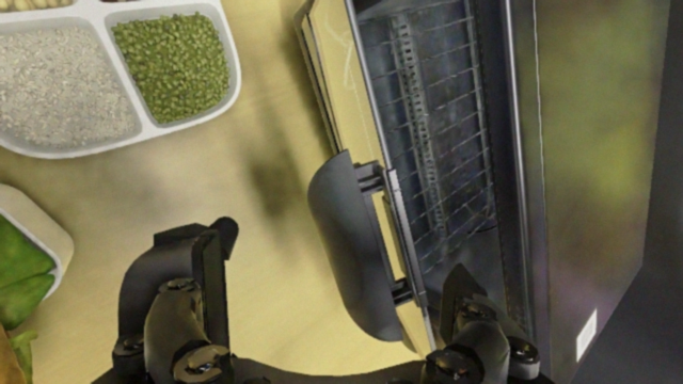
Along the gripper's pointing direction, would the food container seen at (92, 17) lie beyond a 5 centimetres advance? yep
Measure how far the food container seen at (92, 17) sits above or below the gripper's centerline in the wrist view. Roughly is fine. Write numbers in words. up fourteen centimetres
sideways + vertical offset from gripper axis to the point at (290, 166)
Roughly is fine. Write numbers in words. left five centimetres, up three centimetres
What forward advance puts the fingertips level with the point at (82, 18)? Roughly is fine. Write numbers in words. seven centimetres
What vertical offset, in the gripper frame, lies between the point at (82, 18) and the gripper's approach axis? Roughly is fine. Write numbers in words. up thirteen centimetres
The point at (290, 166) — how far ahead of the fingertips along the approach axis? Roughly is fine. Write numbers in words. seventeen centimetres
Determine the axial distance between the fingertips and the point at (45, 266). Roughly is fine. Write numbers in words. three centimetres
